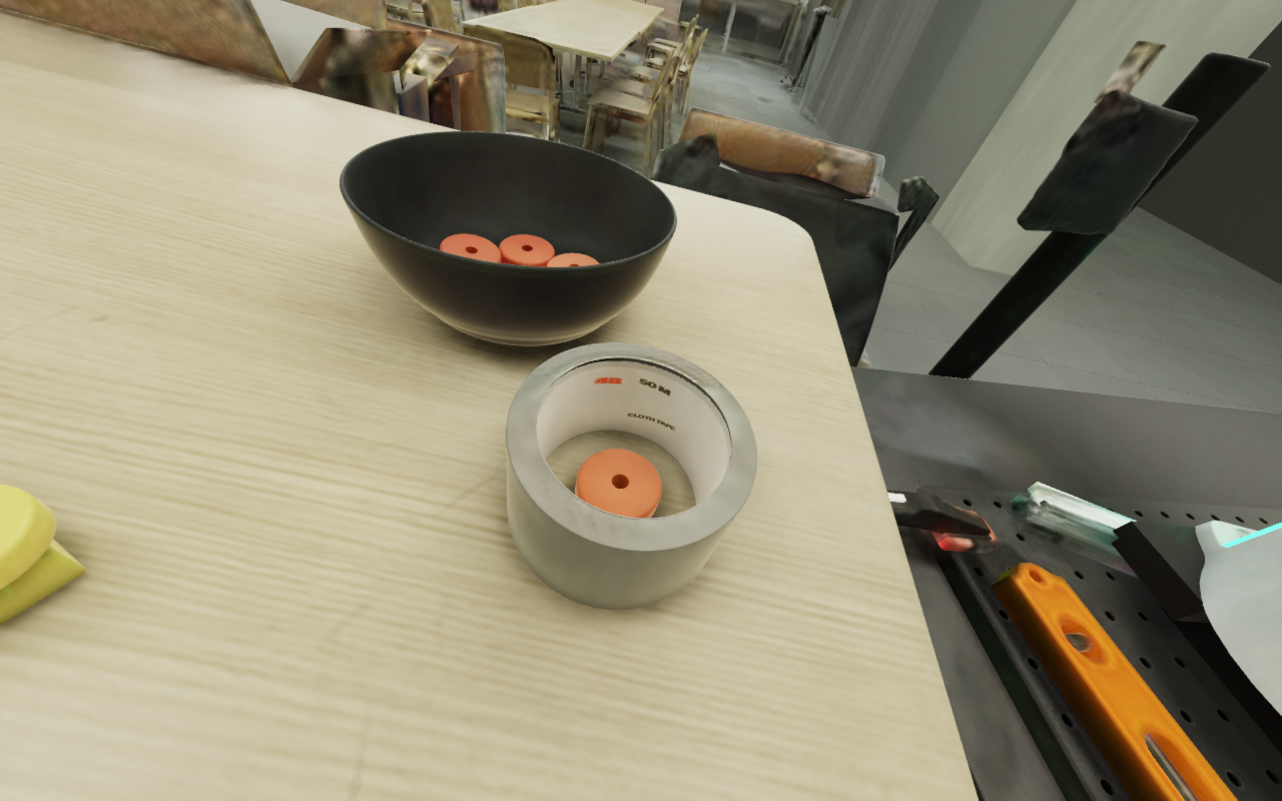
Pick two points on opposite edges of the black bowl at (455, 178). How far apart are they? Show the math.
Actual size: about 14.0 cm
Opposite edges: (347, 206), (656, 268)
Size in pixels = sqrt((656 - 347)^2 + (268 - 206)^2) = 315 px
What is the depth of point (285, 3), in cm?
59.1
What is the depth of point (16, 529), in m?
0.121
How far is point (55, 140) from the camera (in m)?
0.311
